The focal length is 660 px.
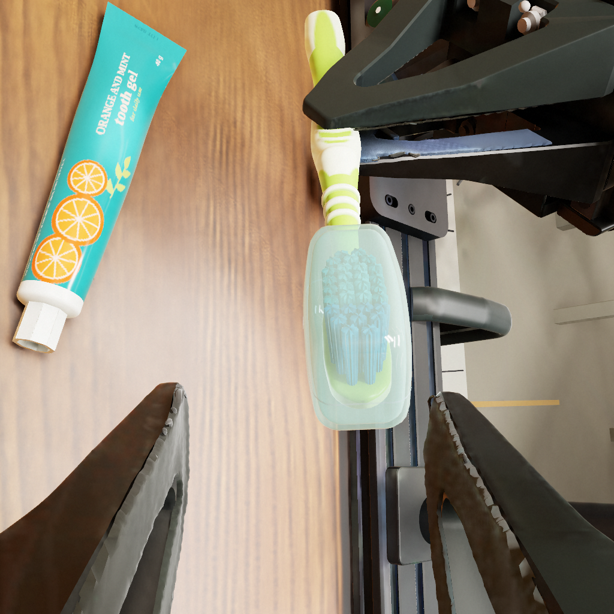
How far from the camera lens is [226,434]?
28.3 cm

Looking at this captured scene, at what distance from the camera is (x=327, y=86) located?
0.573ft

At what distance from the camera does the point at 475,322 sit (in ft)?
1.223

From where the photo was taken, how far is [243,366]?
296mm

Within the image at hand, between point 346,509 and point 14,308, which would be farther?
point 346,509

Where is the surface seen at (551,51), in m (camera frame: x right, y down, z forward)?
(0.060, -0.062, 0.162)

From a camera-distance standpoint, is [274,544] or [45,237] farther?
[274,544]

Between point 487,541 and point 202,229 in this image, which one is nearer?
point 487,541

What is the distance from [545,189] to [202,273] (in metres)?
0.152

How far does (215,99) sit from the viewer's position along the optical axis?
0.309 meters

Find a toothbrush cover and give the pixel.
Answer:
(356, 288)

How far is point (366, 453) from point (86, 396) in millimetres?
150

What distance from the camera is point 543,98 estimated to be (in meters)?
0.171

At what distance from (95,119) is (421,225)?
0.186 metres

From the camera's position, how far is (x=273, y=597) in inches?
11.31

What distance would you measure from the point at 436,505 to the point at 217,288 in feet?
0.705

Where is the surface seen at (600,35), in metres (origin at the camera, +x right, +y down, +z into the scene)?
(0.071, -0.066, 0.161)

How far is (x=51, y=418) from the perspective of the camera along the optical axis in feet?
0.757
